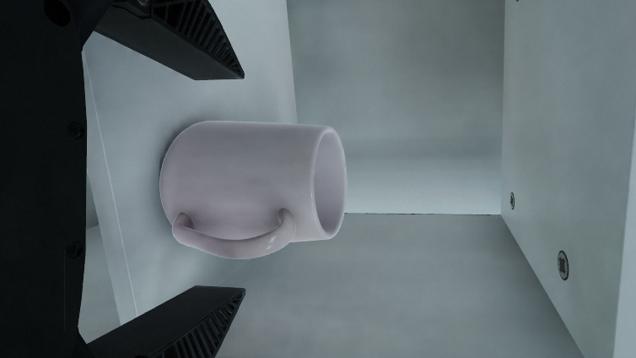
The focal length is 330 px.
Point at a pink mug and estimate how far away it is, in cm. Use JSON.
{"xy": [237, 183], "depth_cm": 18.4}
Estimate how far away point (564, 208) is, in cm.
18.6
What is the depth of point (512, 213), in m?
0.316
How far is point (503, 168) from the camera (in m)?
0.353
